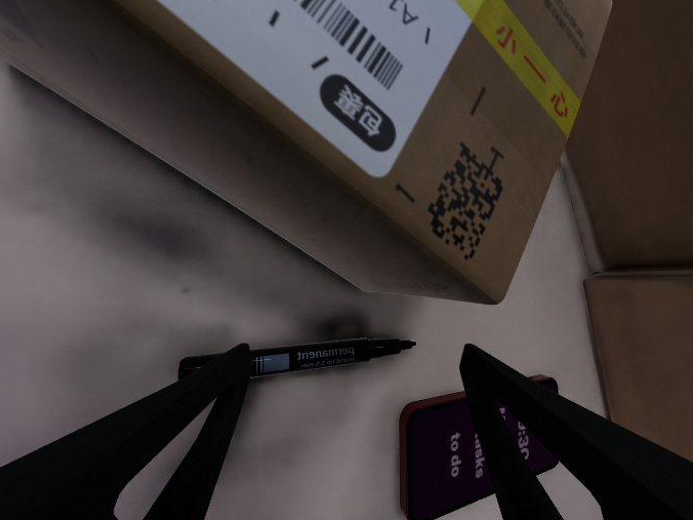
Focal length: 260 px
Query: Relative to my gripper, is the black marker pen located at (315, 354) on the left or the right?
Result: left
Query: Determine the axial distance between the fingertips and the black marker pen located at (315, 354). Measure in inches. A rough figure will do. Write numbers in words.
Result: one inch
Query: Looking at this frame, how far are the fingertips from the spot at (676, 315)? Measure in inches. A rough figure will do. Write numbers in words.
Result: eleven inches
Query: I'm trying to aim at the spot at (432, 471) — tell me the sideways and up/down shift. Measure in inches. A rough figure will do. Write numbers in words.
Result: two inches right; five inches down
